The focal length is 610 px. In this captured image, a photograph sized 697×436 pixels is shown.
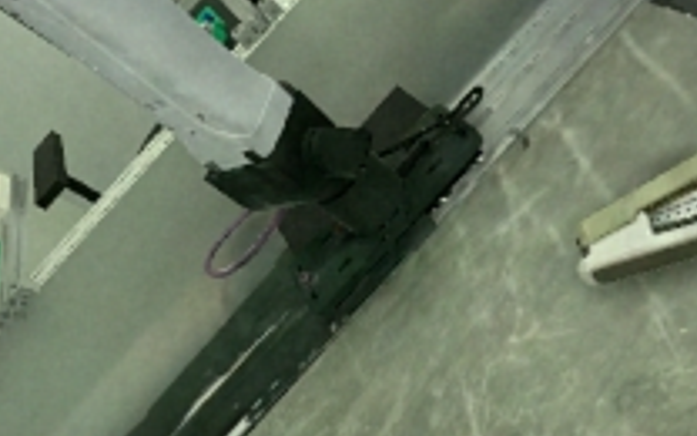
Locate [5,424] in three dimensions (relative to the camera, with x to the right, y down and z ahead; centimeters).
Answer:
(-41.5, 24.8, 82.1)

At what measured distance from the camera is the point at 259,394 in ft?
1.753

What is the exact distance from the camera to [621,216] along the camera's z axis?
1.183 feet

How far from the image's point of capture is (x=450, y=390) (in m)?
0.417

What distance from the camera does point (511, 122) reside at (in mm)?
495

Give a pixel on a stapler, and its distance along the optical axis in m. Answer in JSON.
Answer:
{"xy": [695, 212], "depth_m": 0.337}

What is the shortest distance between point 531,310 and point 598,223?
0.245ft

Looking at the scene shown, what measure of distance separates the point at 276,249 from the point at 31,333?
0.485 metres

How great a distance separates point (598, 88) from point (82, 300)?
2.311 feet

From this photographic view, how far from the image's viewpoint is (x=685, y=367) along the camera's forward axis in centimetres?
32.6

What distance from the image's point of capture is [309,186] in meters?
0.411

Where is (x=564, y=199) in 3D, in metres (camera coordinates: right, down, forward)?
(0.157, -0.015, 0.423)

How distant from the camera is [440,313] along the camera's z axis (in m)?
0.451

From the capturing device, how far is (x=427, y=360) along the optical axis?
1.445ft

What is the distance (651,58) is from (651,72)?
0.042 ft
